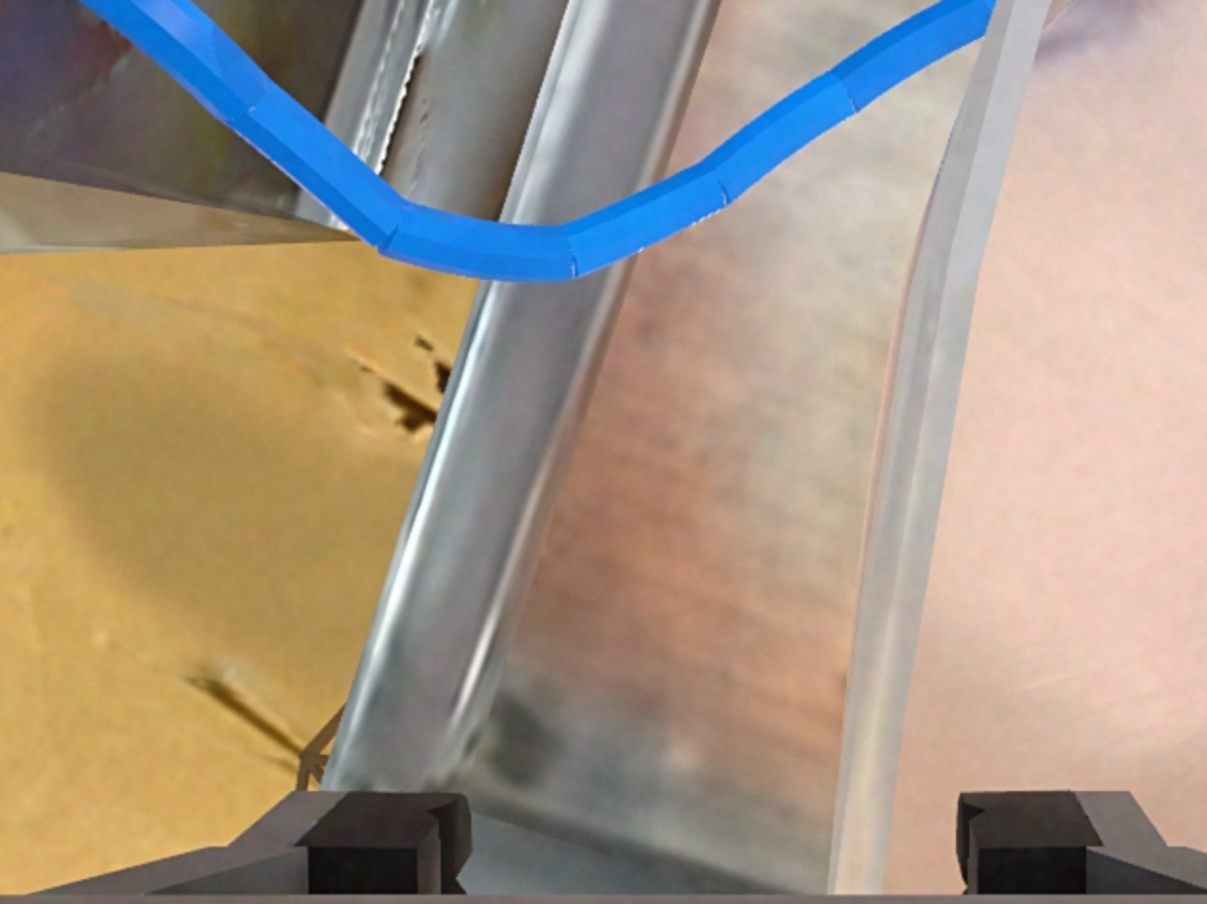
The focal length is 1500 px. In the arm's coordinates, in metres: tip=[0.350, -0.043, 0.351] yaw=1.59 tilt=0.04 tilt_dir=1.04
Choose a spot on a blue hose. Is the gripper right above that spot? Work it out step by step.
Blue hose: pixel (338, 169)
Going straight down, the gripper lands at: (749, 489)
Error right in the image ≈ -0.072 m
Error up in the image ≈ 0.074 m
Image right, in the arm's axes = (cos(yaw), sin(yaw)) = (cos(1.59), sin(1.59)) = (-0.019, 1.000)
Image up, in the arm's axes = (-sin(yaw), cos(yaw)) = (-1.000, -0.019)
Move = error right × image right + error up × image up = -0.072 × (-0.019, 1.000) + 0.074 × (-1.000, -0.019) = (-0.073, -0.073) m
Goal = tip + move = (0.350, -0.043) + (-0.073, -0.073) = (0.277, -0.116) m
Distance to move = √((-0.073)² + (-0.073)²) = 0.103 m
Lined up (within 0.02 m)? 0.103 ≥ 0.02, so no
